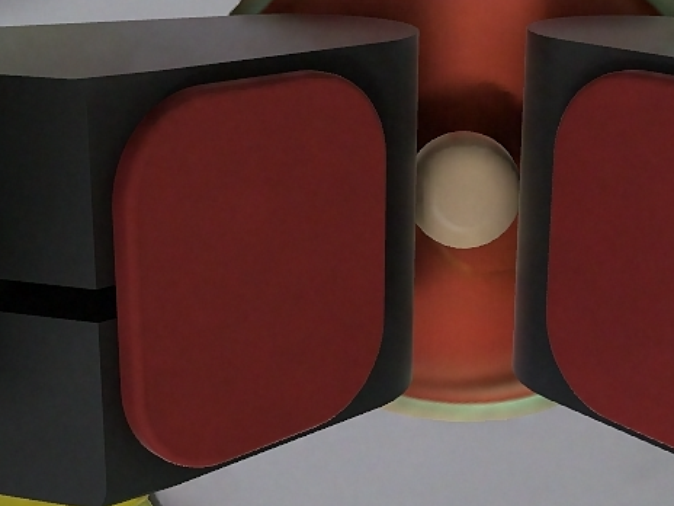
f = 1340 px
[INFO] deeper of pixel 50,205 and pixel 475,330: pixel 475,330
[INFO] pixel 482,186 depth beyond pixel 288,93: 27 millimeters
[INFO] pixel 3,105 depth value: 109 millimeters
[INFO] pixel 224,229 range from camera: 116 millimeters
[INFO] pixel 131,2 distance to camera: 252 millimeters
